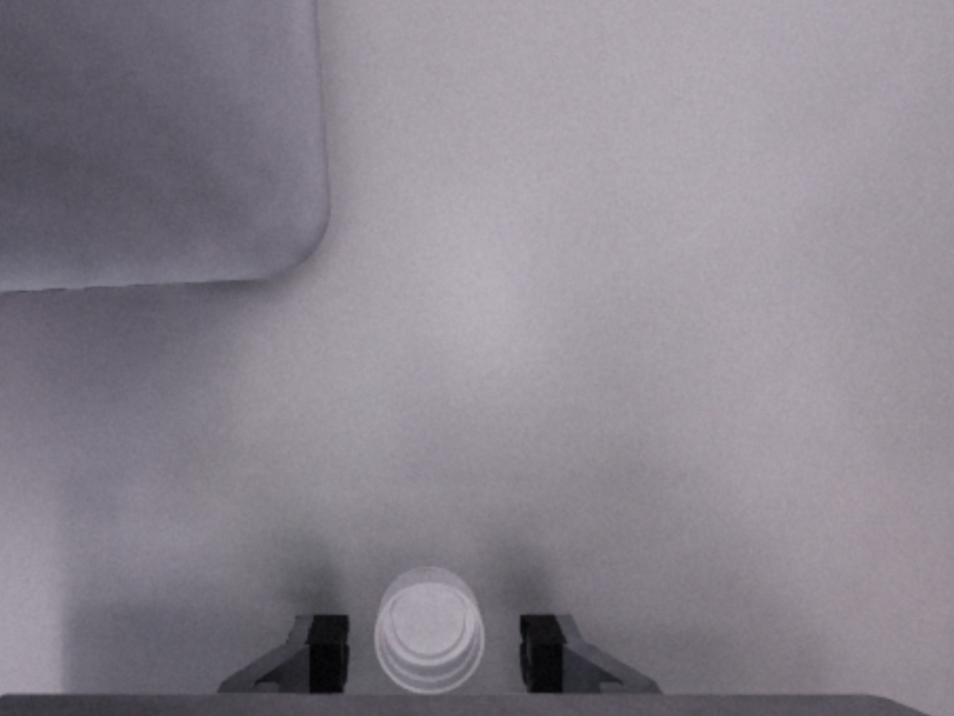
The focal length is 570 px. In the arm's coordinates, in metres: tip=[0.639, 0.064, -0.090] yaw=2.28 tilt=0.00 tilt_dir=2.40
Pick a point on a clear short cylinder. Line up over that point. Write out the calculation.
Clear short cylinder: at (424, 649)
Where the gripper would land: (433, 619)
Gap right in the image ~ -0.003 m
Gap up in the image ~ -0.009 m
Image right, in the arm's axes = (cos(yaw), sin(yaw)) = (cos(2.28), sin(2.28)) = (-0.651, 0.759)
Image up, in the arm's axes = (-sin(yaw), cos(yaw)) = (-0.759, -0.651)
Move = gap right * image right + gap up * image up = -0.003 * (-0.651, 0.759) + (-0.009) * (-0.759, -0.651) = (0.009, 0.004) m
Goal = tip + move = (0.639, 0.064) + (0.009, 0.004) = (0.648, 0.068) m
Length of the move = sqrt(0.009**2 + 0.004**2) = 0.010 m
Already lined up (within 0.02 m)? 0.010 < 0.02, so yes
